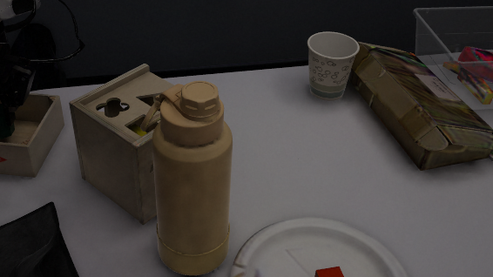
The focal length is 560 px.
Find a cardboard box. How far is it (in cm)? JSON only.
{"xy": [396, 97], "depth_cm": 90.6}
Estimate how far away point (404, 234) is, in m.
0.770
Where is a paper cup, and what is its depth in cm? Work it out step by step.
Position in the image: (327, 81)
Opposite edges: (333, 32), (333, 100)
Size in the image = 100 - 32 = 68 px
Real size: about 12.2 cm
Distance from the camera = focal length * real size / size in the image = 560 * 12.2 / 68 = 100.5 cm
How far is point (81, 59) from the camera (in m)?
2.195
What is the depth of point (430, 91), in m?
0.933
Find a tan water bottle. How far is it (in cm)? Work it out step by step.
Position in the image: (184, 187)
Opposite edges: (155, 198), (229, 197)
Size in the image = sqrt((229 - 155)^2 + (198 - 197)^2) = 74 px
Real size: about 8.6 cm
Distance from the camera = focal length * real size / size in the image = 560 * 8.6 / 74 = 65.1 cm
